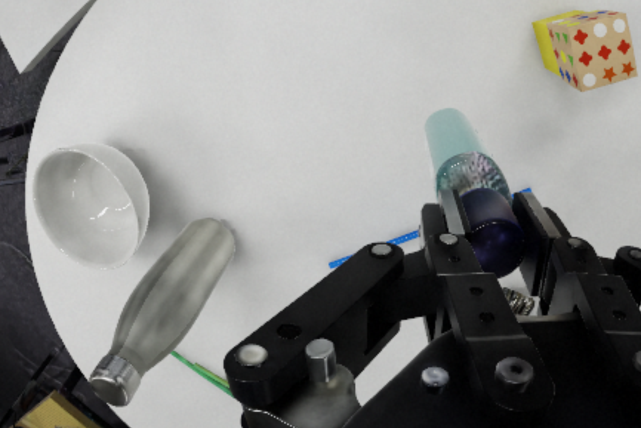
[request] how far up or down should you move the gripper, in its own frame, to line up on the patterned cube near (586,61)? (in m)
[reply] up by 0.045
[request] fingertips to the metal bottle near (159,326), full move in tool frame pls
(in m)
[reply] left by 0.233, down by 0.168, forward by 0.117
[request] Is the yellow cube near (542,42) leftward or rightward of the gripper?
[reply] right
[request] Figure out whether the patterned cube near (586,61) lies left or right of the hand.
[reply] right
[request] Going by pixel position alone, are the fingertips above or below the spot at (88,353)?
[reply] above
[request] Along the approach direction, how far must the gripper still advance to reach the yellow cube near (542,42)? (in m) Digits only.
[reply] 0.273
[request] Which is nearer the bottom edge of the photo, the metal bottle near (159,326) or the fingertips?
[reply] the metal bottle near (159,326)
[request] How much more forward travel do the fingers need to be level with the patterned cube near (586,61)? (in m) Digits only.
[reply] 0.189
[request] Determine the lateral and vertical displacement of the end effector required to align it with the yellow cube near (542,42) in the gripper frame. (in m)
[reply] right by 0.106, up by 0.052
